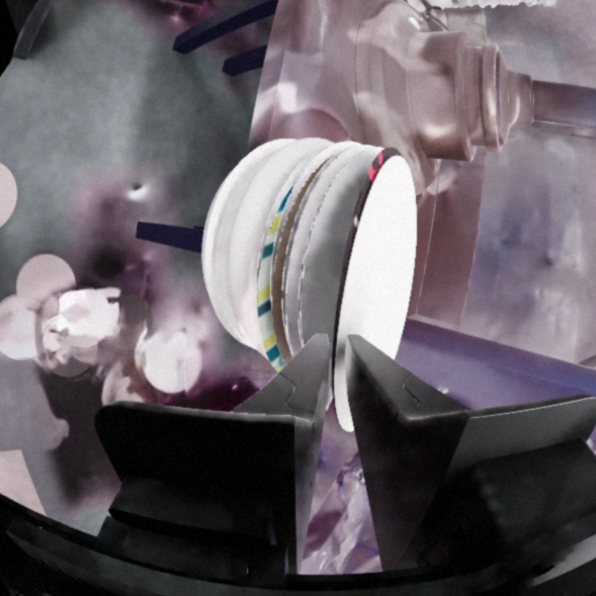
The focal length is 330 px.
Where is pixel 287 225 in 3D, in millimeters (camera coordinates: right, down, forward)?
(-4, -30, 134)

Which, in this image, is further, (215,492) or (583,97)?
(583,97)

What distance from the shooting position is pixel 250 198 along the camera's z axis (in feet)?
0.474

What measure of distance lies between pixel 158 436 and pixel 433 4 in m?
0.530

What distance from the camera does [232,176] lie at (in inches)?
6.28

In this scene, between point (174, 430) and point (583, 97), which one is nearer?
point (174, 430)

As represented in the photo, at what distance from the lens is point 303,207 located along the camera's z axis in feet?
0.443

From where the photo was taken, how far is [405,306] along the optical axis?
211 millimetres

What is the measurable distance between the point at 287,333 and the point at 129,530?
0.347 ft

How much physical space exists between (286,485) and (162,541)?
0.069ft

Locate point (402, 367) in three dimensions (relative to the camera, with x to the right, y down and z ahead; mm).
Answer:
(26, 18, 79)

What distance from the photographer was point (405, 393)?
0.217ft

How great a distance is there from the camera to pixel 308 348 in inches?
3.69

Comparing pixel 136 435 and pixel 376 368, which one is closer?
pixel 136 435

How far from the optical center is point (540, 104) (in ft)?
0.775

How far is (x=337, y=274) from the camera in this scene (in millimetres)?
149
